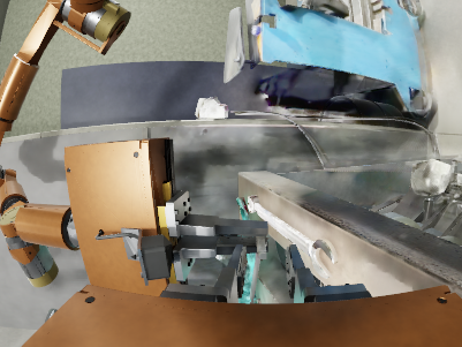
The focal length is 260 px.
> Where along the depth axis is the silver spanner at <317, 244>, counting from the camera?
9.9 in
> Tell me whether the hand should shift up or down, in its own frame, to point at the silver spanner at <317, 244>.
down
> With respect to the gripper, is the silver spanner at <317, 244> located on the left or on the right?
right
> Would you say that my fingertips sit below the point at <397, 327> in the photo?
no
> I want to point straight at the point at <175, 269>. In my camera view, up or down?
down
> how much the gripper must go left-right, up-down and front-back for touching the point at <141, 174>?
3.4 in to the left, 2.1 in up and 0.3 in forward
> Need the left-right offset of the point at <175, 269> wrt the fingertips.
2.8 in to the left
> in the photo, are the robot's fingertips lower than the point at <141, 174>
yes
